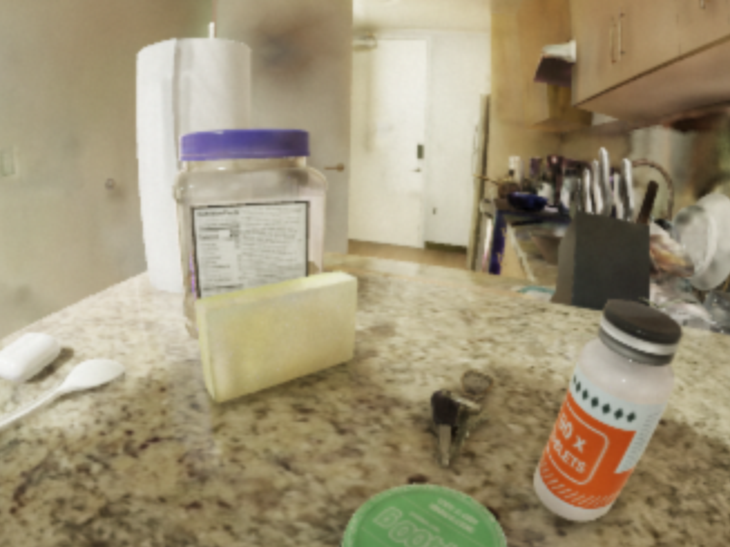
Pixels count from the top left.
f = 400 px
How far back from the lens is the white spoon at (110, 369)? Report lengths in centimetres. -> Approx. 24.7 cm
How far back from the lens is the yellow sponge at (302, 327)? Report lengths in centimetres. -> Approx. 26.9 cm
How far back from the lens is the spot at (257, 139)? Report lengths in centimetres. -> Approx. 27.9 cm
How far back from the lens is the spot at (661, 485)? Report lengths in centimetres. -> Approx. 17.5 cm
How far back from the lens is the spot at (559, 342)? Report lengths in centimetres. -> Approx. 35.6 cm
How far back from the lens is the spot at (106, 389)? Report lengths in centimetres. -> Approx. 23.6 cm
